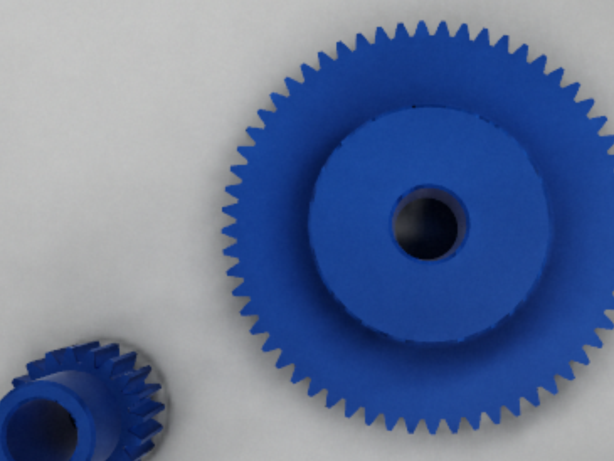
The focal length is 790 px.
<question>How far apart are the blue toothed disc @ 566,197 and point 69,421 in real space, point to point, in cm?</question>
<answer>8.8</answer>
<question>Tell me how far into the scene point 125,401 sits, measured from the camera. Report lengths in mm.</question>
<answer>123</answer>
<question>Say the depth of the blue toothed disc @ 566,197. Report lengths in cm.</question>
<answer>11.5</answer>
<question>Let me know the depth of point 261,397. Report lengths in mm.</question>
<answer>130</answer>
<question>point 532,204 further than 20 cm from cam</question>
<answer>Nope</answer>
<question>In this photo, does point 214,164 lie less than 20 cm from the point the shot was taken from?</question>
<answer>Yep</answer>
